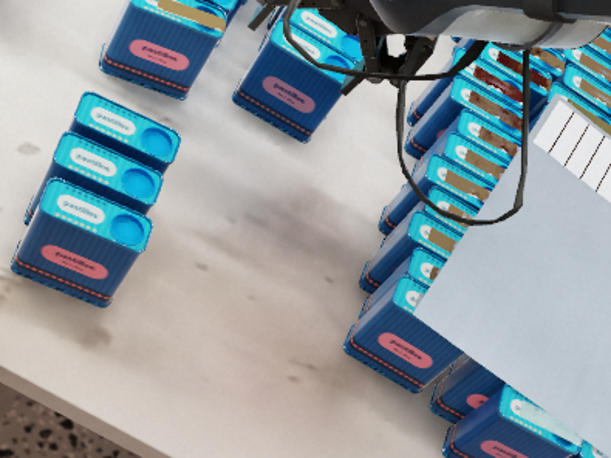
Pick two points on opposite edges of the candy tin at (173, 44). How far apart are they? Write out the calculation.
Physical size ≈ 8.3 cm
Opposite edges: (115, 21), (208, 58)
Apparent size = √((208 - 115)² + (58 - 21)²) = 100 px
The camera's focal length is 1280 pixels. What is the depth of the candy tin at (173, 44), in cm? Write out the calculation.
Distance from the camera = focal length × physical size / apparent size = 1280 × 8.3 / 100 = 106.2 cm
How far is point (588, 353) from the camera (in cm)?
112.3
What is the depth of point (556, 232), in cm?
116.9
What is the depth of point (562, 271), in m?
1.15
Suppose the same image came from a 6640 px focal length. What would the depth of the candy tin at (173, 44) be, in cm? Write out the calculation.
Distance from the camera = focal length × physical size / apparent size = 6640 × 8.3 / 100 = 551.1 cm
